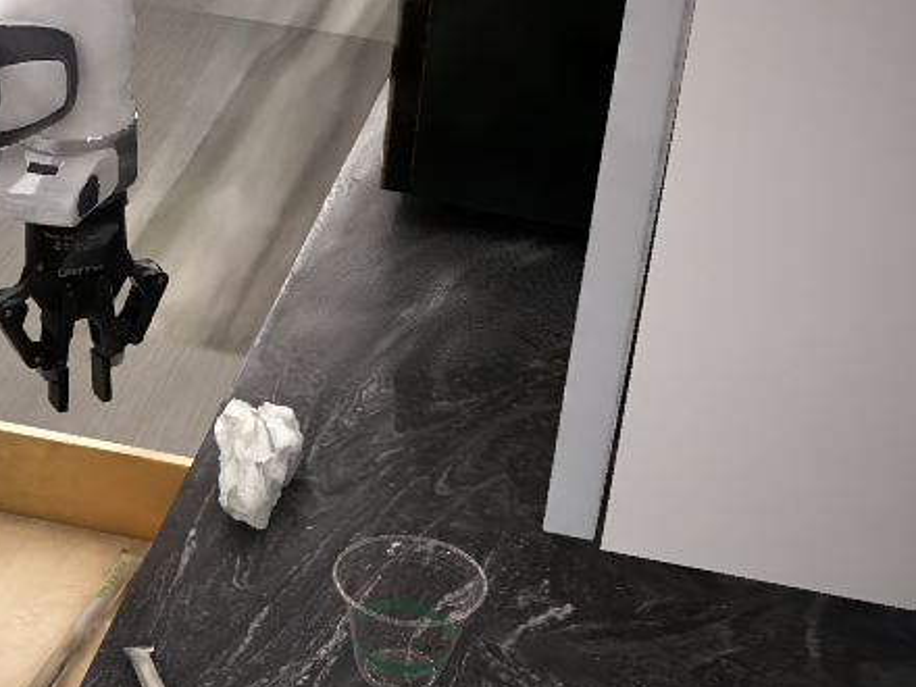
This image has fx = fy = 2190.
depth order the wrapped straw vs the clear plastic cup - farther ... the wrapped straw
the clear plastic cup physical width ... 0.09 meters
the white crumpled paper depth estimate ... 1.59 meters
